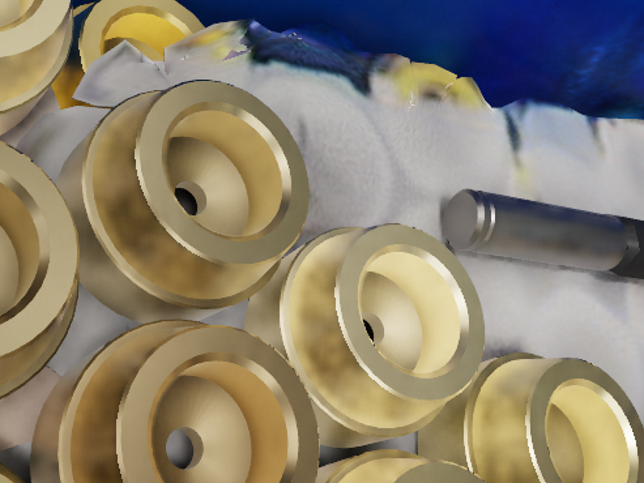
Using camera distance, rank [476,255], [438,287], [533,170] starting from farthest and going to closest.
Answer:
[533,170], [476,255], [438,287]

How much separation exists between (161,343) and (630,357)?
14.0 centimetres

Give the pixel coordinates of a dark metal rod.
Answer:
[525, 231]

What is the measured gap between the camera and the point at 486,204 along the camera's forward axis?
0.179 meters

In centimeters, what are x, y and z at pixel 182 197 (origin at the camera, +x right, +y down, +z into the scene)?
(-2.7, -0.8, 15.3)

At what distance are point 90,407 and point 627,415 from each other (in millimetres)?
105

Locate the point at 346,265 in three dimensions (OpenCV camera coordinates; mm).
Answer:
(4, 4, 135)

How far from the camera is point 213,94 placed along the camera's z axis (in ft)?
0.428

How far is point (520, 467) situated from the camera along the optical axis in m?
0.144

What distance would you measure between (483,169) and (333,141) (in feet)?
0.150

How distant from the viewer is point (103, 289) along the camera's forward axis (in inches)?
5.19

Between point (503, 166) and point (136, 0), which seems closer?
point (136, 0)

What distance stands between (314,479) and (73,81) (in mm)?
90

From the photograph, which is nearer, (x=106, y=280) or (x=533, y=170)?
(x=106, y=280)

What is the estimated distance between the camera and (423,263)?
14.8 centimetres

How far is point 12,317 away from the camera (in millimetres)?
100

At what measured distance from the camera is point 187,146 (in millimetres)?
139

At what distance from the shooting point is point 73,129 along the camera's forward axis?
0.144 m
